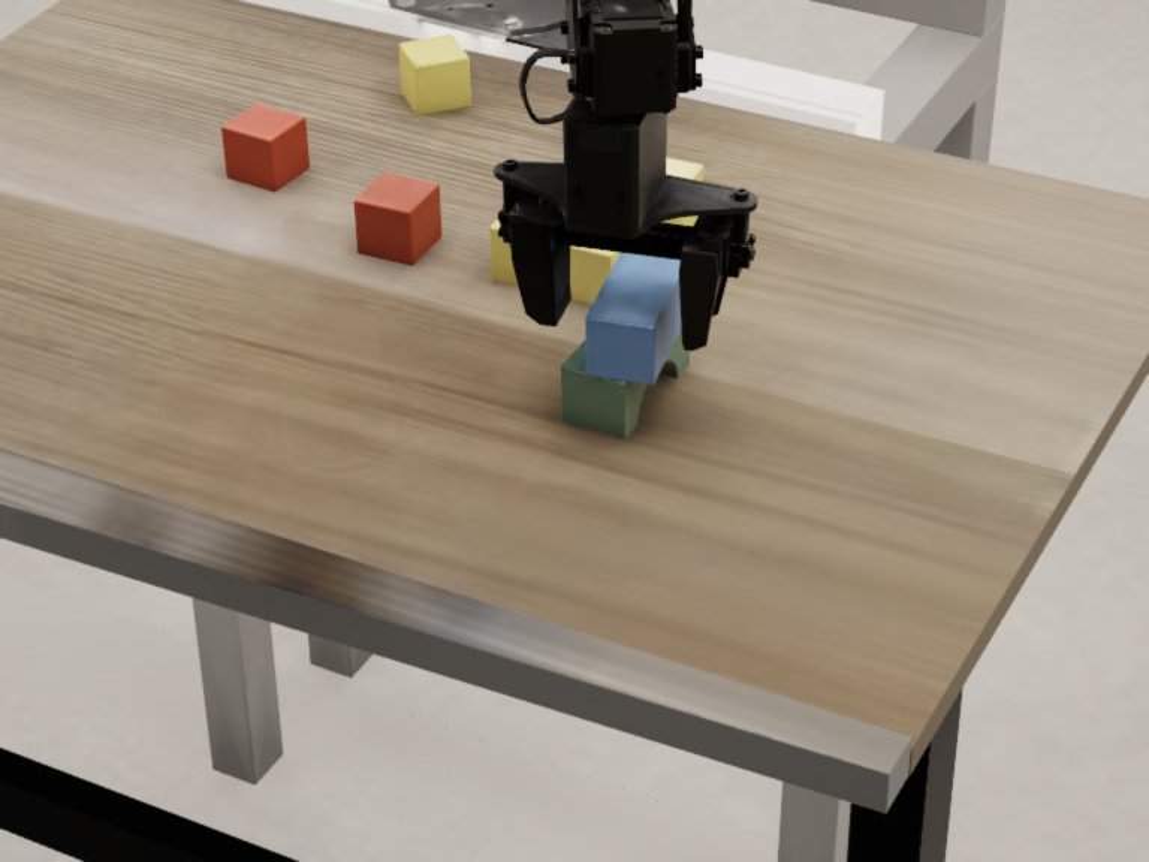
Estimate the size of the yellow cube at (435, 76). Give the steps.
Real span ≈ 3.8 cm
Edges: (429, 39), (441, 111)
Apparent span = √((441 − 429)² + (111 − 39)²) = 73 px
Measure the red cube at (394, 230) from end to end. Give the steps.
Real span ≈ 4.0 cm
Edges: (388, 260), (407, 176)
Apparent span = √((407 − 388)² + (260 − 176)²) = 86 px
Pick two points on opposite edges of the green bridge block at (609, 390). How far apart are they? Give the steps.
Real span ≈ 3.4 cm
Edges: (561, 377), (641, 400)
Apparent span = √((641 − 561)² + (400 − 377)²) = 83 px
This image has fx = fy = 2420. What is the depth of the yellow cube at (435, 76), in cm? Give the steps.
Distance from the camera = focal length × real span / apparent span = 2420 × 3.8 / 73 = 126.0 cm
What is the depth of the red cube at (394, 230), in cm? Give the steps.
Distance from the camera = focal length × real span / apparent span = 2420 × 4.0 / 86 = 112.6 cm
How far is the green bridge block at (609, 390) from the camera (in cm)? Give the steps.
Distance from the camera = focal length × real span / apparent span = 2420 × 3.4 / 83 = 99.1 cm
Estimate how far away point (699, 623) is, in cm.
88.2
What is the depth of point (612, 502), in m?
0.943
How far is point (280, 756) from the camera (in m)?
1.881
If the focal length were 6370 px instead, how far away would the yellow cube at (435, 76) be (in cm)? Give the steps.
Distance from the camera = focal length × real span / apparent span = 6370 × 3.8 / 73 = 331.6 cm
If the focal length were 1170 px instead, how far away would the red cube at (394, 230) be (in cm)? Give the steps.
Distance from the camera = focal length × real span / apparent span = 1170 × 4.0 / 86 = 54.4 cm
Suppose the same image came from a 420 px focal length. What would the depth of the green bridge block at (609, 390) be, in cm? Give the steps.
Distance from the camera = focal length × real span / apparent span = 420 × 3.4 / 83 = 17.2 cm
